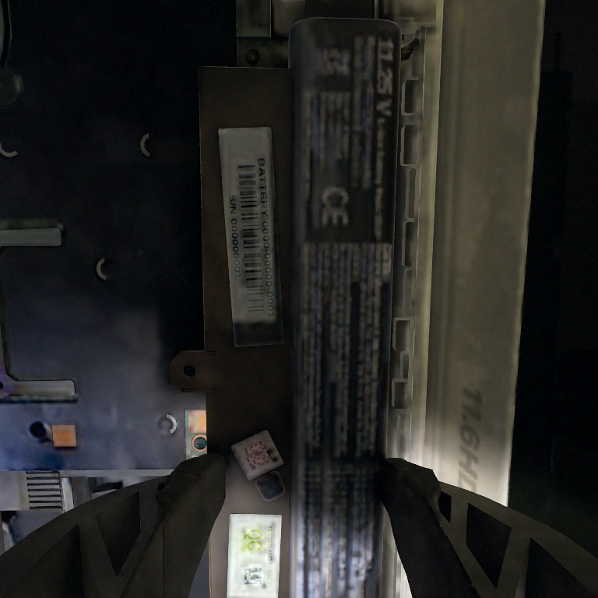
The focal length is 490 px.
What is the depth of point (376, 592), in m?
0.11
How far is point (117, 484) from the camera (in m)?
0.15
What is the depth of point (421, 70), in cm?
12.2
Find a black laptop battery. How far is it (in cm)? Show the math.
Position in the image: (272, 409)
Edge pixels: (203, 295), (391, 302)
Size in the image = sqrt((391 - 203)^2 + (302 - 295)^2) = 188 px
True size ≈ 4.0 cm
Depth = focal length * true size / size in the image = 490 * 4.0 / 188 = 10.4 cm
